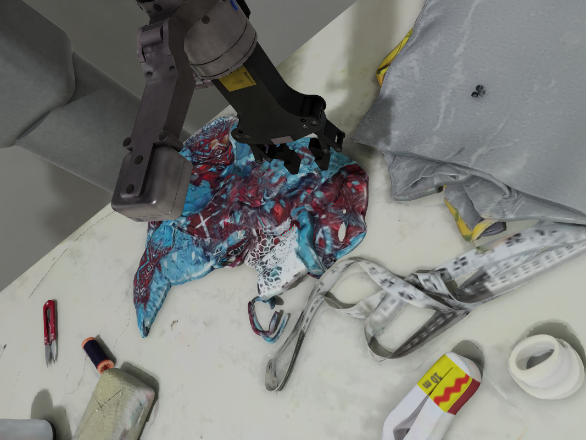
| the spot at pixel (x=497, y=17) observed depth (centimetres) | 56.9 |
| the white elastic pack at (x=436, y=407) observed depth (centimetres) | 43.6 |
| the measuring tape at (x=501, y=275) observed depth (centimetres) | 47.9 |
